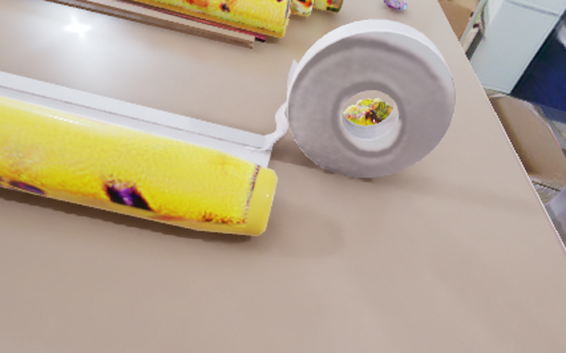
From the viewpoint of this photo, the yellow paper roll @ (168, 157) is 12 cm away.
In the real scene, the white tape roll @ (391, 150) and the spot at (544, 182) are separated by 37 cm, point to point.
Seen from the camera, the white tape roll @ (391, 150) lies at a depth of 16 cm.
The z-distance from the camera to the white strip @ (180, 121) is 17 cm.
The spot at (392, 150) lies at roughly 16 cm from the camera.
